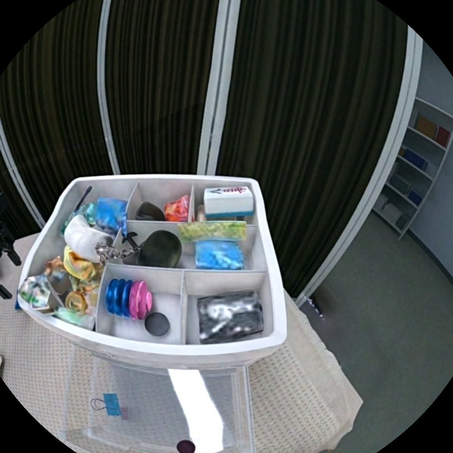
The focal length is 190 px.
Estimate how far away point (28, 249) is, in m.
0.331
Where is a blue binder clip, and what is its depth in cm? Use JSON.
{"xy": [110, 404], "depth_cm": 11.6}
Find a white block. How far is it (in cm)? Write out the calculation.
Pixel: (216, 199)
Endpoints: (204, 203), (253, 200)
Size in pixels = √((253 − 204)² + (203 − 200)²) = 49 px
Real size ≈ 4.2 cm
Distance = focal length × real size / size in pixels = 190 × 4.2 / 49 = 16.3 cm
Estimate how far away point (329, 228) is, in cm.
66.0
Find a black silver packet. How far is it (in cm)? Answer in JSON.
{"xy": [213, 317], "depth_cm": 12.0}
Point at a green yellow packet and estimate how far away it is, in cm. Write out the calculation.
Pixel: (198, 229)
Endpoints: (178, 232), (245, 230)
Size in pixels = √((245 − 178)² + (232 − 230)²) = 67 px
Real size ≈ 5.5 cm
Distance = focal length × real size / size in pixels = 190 × 5.5 / 67 = 15.6 cm
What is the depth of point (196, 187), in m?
0.183
